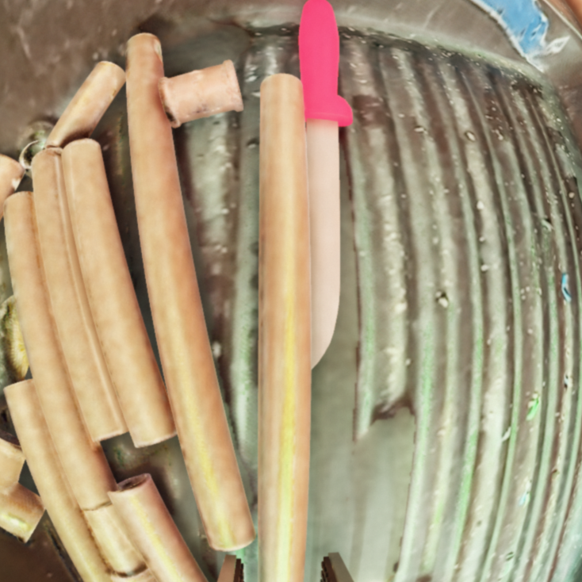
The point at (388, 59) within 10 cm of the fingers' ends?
No.

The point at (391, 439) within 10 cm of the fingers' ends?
Yes.

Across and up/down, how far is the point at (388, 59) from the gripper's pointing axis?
Right by 6.3 cm and up by 25.7 cm.

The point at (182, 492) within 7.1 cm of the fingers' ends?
Yes.

